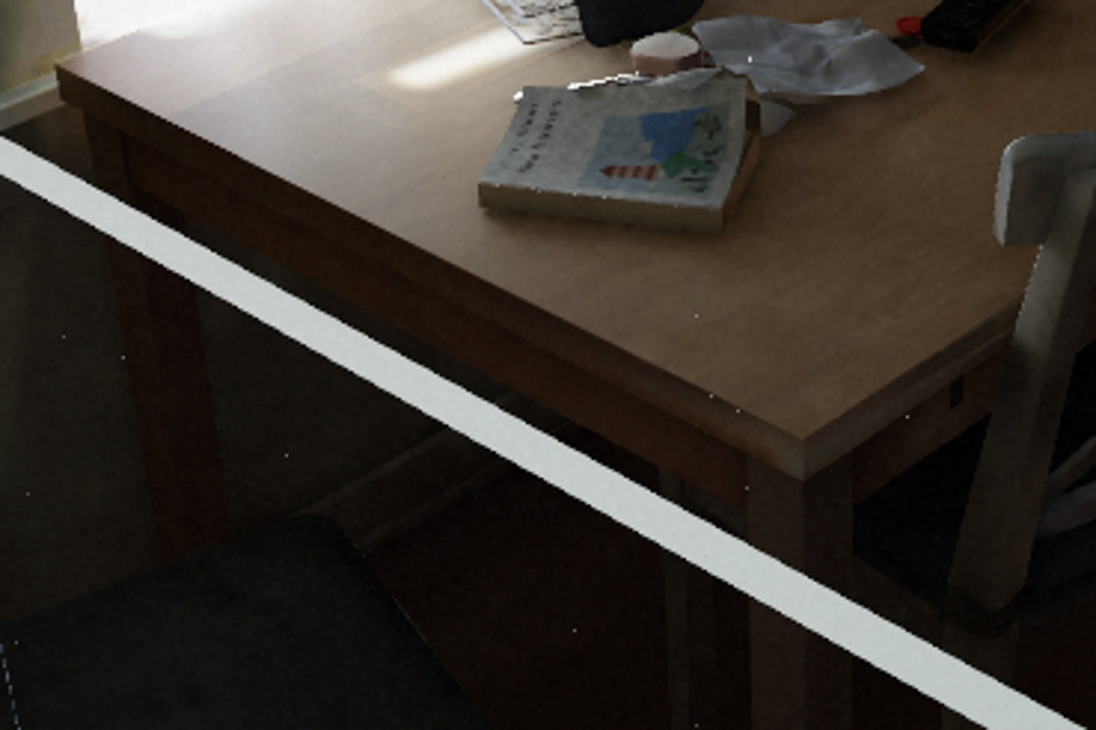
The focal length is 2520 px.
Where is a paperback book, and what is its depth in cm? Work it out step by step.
Pixel: (580, 149)
Endpoints: (508, 130), (756, 158)
Size in the image = sqrt((756 - 508)^2 + (158 - 130)^2) = 250 px
Real size ≈ 20.2 cm
Distance = focal length * real size / size in the image = 2520 * 20.2 / 250 = 203.6 cm
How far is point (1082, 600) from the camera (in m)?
2.032
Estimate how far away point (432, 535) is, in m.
2.856
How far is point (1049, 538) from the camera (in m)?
2.031
